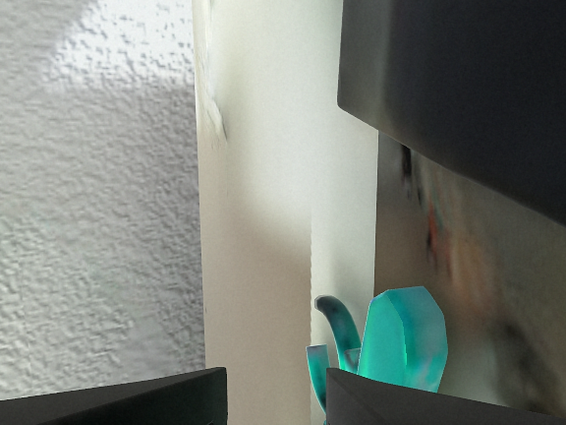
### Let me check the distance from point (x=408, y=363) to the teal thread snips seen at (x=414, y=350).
Taking depth into account, point (x=408, y=363) and the teal thread snips seen at (x=414, y=350) are 0.1 inches apart.

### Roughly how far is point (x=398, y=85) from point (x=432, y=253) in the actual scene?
The vector from point (x=398, y=85) to point (x=432, y=253) has a length of 1.6 inches.

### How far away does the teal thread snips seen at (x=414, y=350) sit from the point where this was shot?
The distance from the camera to the teal thread snips seen at (x=414, y=350) is 3.7 inches.

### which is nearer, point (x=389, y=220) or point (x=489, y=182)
Looking at point (x=389, y=220) and point (x=489, y=182), the camera sits closer to point (x=489, y=182).

